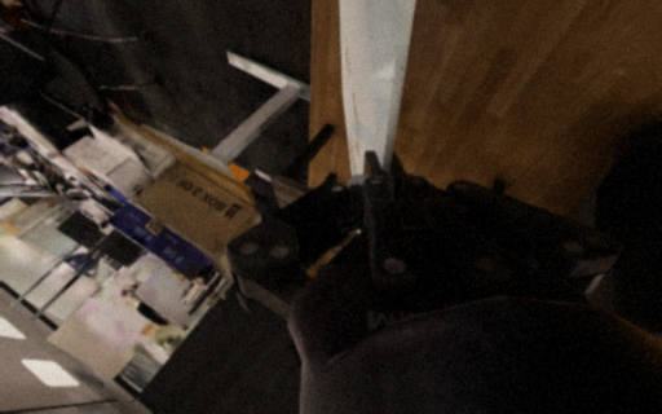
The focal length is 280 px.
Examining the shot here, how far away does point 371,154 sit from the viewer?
160 millimetres

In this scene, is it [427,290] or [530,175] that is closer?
[427,290]

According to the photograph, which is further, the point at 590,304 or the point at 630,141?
the point at 630,141

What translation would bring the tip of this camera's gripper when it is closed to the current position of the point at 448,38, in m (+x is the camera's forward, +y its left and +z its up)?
(0.217, -0.132, 0.208)

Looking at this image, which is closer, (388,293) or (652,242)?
(388,293)

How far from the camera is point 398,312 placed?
7.3 centimetres

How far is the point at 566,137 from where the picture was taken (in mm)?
406

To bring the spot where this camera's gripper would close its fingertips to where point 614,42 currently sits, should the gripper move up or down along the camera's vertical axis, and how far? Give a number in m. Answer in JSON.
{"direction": "up", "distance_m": 0.157}

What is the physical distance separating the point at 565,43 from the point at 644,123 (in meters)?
0.144

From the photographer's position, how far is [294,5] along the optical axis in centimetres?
125.6

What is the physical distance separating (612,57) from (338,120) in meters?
0.418

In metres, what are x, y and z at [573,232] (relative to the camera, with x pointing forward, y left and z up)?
(0.096, -0.082, -0.009)

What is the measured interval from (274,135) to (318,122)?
150.2 cm

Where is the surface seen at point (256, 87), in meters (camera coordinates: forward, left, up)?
(1.775, 0.467, 0.751)

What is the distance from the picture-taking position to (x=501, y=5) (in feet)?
1.104

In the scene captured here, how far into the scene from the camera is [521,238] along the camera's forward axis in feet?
0.373

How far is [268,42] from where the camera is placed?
4.833 ft

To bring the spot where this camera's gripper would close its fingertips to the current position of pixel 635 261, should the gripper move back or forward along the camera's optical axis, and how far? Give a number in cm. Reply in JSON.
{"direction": "forward", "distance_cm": 9.2}

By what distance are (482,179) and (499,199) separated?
18.59 inches

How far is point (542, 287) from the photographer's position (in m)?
0.079

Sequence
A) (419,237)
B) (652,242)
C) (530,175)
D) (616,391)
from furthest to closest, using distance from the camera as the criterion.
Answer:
1. (530,175)
2. (652,242)
3. (419,237)
4. (616,391)

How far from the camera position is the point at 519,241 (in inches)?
4.52

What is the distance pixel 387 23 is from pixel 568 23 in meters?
0.352

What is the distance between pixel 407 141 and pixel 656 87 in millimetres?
319

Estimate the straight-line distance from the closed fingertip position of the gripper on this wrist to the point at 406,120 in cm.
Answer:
38.9

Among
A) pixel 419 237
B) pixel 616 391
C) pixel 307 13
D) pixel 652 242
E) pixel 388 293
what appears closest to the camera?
pixel 616 391

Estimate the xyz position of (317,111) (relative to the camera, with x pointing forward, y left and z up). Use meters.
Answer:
(0.619, 0.030, 0.208)
